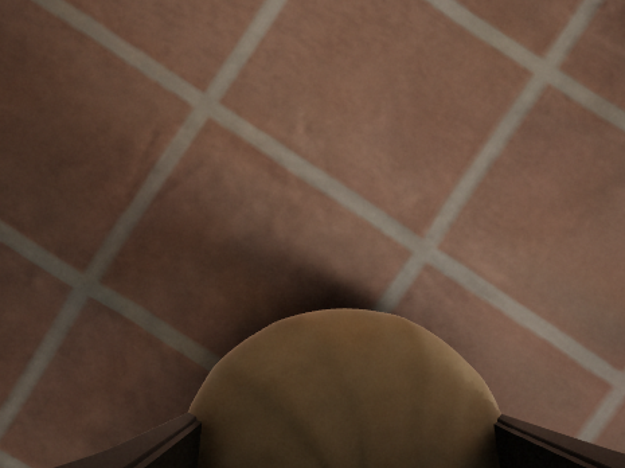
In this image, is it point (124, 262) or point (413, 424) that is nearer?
point (413, 424)

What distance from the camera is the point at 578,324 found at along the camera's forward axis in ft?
0.381

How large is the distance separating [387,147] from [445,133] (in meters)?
0.011

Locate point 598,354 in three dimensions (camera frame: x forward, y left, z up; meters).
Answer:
(0.117, -0.054, -0.023)

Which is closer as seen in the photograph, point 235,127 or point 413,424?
point 413,424

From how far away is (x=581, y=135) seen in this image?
0.365 feet

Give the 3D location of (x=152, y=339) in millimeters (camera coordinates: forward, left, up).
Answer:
(113, 30, -20)

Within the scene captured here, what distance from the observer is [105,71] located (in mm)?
111

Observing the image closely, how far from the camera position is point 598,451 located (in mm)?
66

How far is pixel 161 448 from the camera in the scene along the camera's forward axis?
0.069m

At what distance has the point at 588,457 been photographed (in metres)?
0.063

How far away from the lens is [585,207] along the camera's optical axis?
11.3 cm

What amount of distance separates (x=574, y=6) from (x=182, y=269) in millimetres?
86

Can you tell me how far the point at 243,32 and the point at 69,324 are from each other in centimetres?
6.3

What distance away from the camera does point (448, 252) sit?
0.366ft

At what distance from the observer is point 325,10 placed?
0.363 ft

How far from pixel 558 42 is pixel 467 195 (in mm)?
32

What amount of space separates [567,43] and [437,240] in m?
0.043

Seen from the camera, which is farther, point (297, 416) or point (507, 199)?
point (507, 199)

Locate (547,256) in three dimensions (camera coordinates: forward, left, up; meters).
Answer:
(0.113, -0.043, -0.004)
